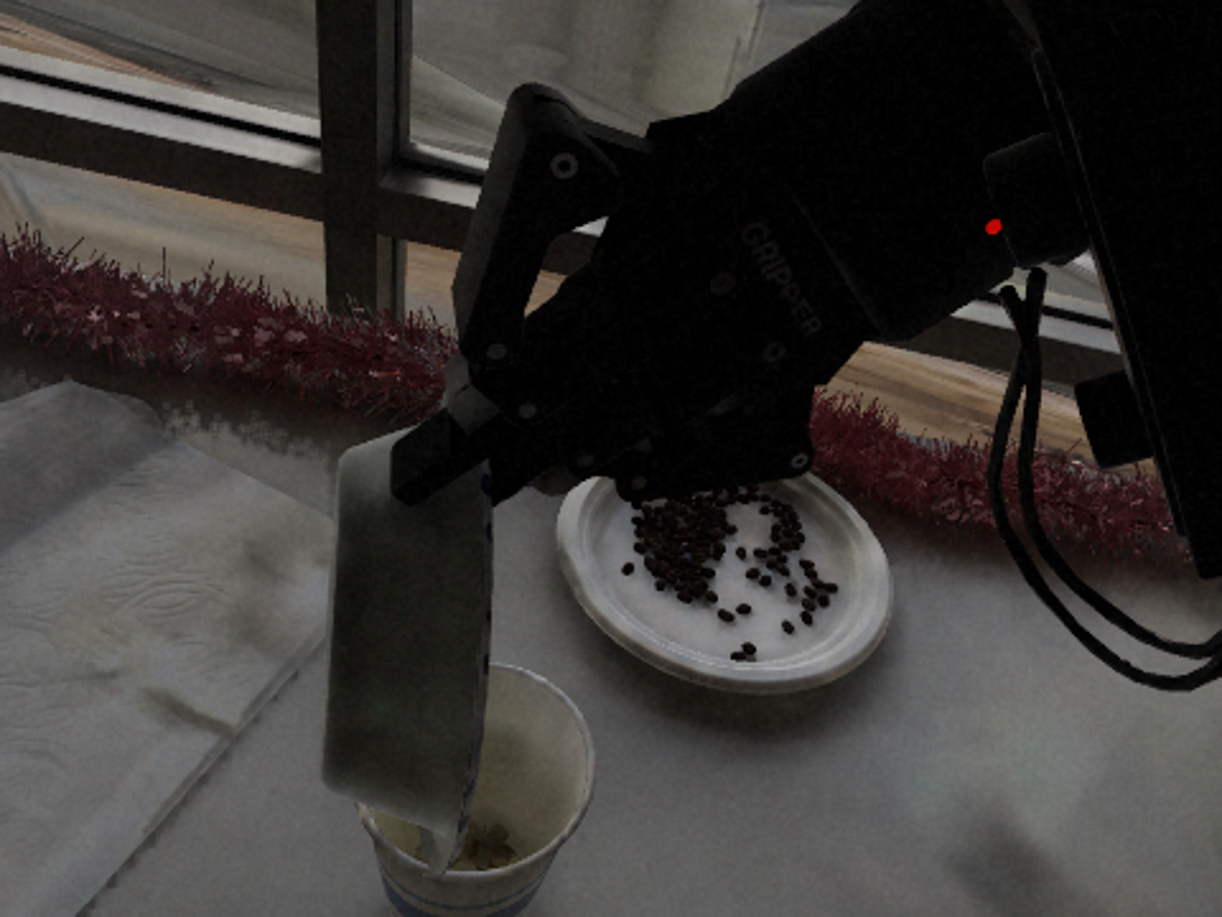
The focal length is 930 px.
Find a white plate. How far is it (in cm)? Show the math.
Position in the image: (833, 554)
Edge pixels: (570, 588), (892, 580)
Size in the image = sqrt((892 - 570)^2 + (588 - 580)^2) = 322 px
Actual size: about 21.1 cm
Depth = focal length * actual size / size in the image = 930 * 21.1 / 322 = 60.9 cm
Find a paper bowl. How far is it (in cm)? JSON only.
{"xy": [434, 729], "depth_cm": 23.4}
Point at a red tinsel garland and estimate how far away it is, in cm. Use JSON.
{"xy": [230, 327], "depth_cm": 60.8}
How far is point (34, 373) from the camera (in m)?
0.598
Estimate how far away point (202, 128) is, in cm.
77.5
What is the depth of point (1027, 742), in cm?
56.4
